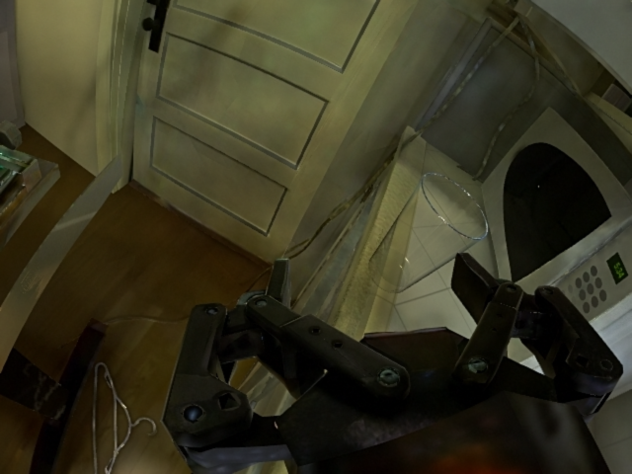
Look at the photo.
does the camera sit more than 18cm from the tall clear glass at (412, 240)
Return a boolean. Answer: True
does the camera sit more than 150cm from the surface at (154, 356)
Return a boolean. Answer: False
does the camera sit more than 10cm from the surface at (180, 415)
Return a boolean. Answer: False
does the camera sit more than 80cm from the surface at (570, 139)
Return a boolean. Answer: False
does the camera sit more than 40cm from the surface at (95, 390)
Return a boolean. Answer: True
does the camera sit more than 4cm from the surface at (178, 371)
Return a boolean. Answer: True
